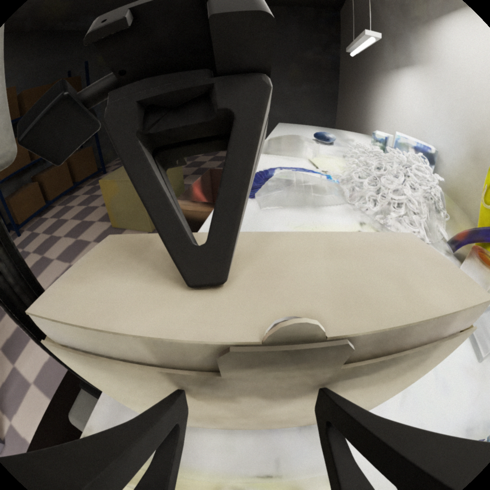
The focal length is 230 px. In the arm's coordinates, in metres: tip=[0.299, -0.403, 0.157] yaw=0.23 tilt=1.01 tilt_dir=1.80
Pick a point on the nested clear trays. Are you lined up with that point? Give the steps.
Nested clear trays: pixel (284, 184)
Spot straight below the gripper: (249, 430)
Gap right in the picture ≈ 0.084 m
Gap up in the picture ≈ 0.431 m
Picture right, in the arm's axes = (cos(yaw), sin(yaw)) = (cos(0.23), sin(0.23)) = (0.974, 0.228)
Picture up, in the arm's axes = (-sin(yaw), cos(yaw)) = (-0.228, 0.974)
Move = gap right × picture right + gap up × picture up = 0.084 × (0.974, 0.228) + 0.431 × (-0.228, 0.974) = (-0.016, 0.439) m
Target = tip + move = (0.299, -0.403) + (-0.016, 0.439) = (0.283, 0.036) m
Distance to move = √((-0.016)² + 0.439²) = 0.439 m
Lined up (within 0.02 m)? 0.439 ≥ 0.02, so no
